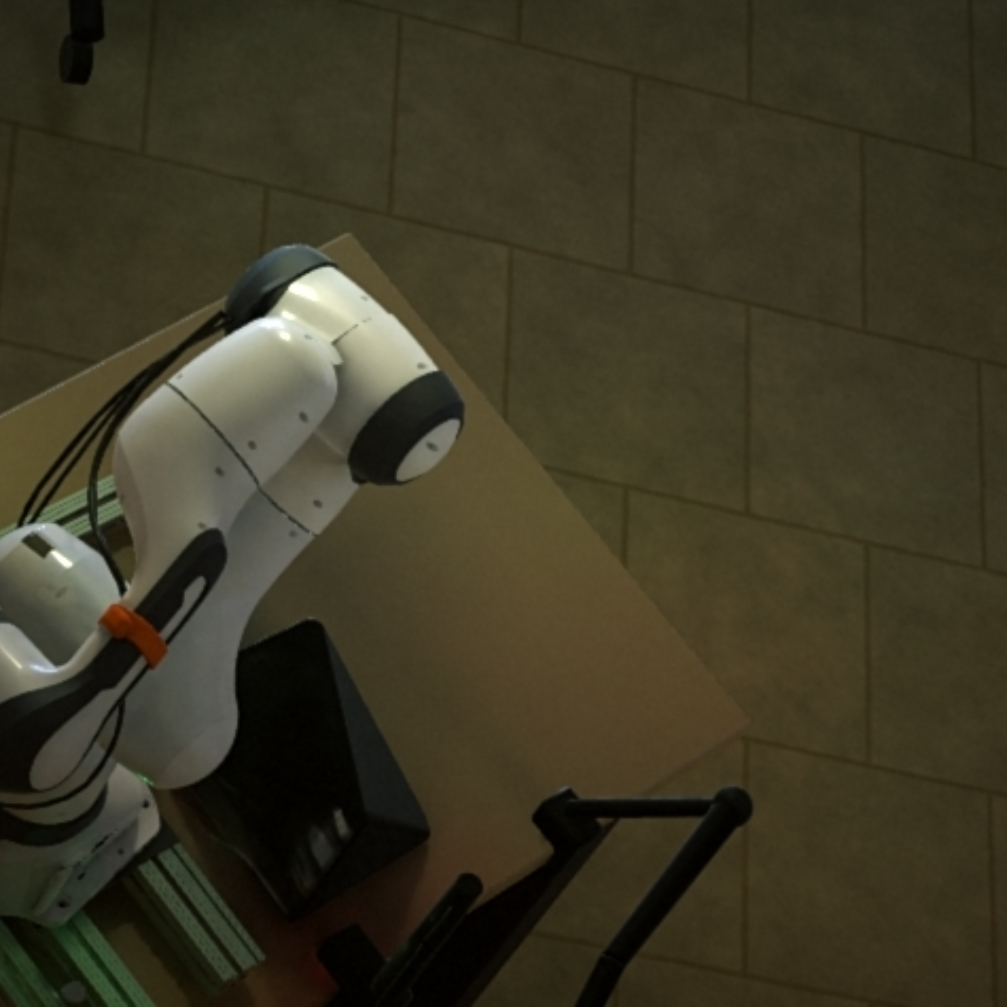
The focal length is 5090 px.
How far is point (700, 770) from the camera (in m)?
5.75
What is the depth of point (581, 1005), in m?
4.36
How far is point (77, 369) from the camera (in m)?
5.73
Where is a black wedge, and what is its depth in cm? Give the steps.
Position in the image: (266, 796)
Endpoints: (212, 816), (377, 727)
Size in pixels = √((377 - 212)² + (816 - 727)²) = 187 px
Physical size ≈ 16.8 cm
Distance from the camera = focal length × physical size / size in pixels = 5090 × 16.8 / 187 = 457.3 cm
